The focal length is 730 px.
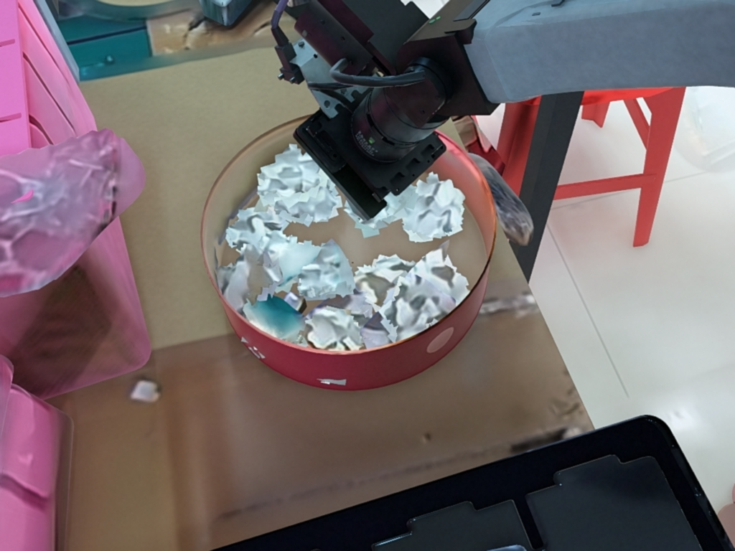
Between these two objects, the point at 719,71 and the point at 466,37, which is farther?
the point at 466,37

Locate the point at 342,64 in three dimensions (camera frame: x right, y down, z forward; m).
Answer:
(-0.017, -0.146, 0.504)

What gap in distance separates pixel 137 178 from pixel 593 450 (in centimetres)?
37.6

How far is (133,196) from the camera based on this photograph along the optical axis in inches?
20.59

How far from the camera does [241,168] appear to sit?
0.741 meters

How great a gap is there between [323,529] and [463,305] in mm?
235

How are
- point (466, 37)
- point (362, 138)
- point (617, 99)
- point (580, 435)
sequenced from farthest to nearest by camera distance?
1. point (617, 99)
2. point (362, 138)
3. point (580, 435)
4. point (466, 37)

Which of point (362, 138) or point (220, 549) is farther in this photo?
point (362, 138)

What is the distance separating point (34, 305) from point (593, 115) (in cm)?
155.6

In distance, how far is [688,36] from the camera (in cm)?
34.1

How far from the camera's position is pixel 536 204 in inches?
48.62

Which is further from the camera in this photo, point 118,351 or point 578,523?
point 118,351

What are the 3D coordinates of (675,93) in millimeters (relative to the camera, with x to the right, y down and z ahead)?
(542, -320, 1278)

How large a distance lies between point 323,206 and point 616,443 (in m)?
0.379

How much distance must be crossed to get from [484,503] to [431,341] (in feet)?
0.590

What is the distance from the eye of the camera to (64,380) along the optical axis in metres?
0.654

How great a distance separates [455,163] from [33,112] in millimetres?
393

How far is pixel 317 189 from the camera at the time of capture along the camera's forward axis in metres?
0.751

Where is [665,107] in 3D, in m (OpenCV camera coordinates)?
(0.534, -0.300, 1.302)

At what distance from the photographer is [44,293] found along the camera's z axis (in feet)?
1.782

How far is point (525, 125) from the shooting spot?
1.291m

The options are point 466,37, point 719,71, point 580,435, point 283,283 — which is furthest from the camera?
point 283,283

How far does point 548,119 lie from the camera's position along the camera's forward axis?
106.3 centimetres
